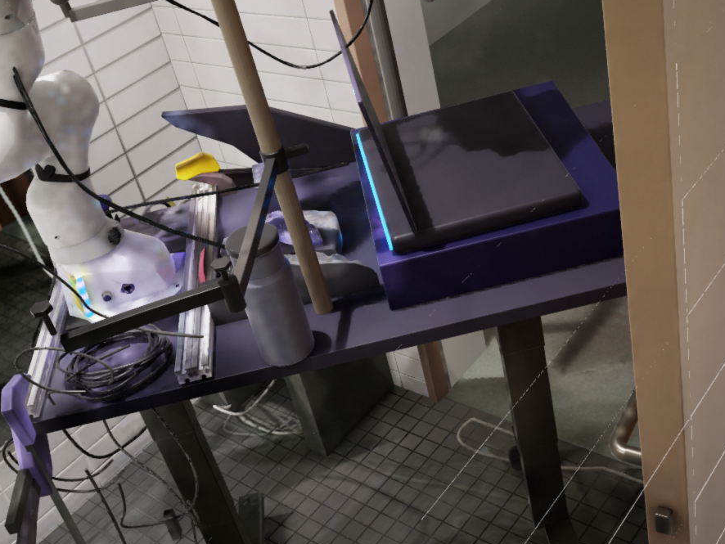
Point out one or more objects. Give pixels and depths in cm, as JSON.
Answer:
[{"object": "laptop", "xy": [507, 155], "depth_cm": 159.2}]

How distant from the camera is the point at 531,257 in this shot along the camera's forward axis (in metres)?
1.487

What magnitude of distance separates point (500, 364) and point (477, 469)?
0.394 metres

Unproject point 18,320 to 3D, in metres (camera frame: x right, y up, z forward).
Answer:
(-0.835, -0.117, 2.360)

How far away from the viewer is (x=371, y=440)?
2599mm

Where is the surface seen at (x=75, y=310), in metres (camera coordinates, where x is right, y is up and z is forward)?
(-0.490, -0.066, 1.661)

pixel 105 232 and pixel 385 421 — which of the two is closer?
pixel 105 232

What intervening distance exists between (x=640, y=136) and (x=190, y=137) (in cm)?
202.6

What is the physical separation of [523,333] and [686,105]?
1.075 m

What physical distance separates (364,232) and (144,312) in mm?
656

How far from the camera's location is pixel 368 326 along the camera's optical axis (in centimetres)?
149.8

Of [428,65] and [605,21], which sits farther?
[428,65]

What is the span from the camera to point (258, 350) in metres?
1.510

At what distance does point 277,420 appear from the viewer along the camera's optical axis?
2.745 meters

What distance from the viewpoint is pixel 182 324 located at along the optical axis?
1.559 m

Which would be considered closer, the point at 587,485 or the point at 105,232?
the point at 105,232

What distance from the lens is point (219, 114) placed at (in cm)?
187.9

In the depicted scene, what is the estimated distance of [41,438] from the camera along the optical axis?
1526mm
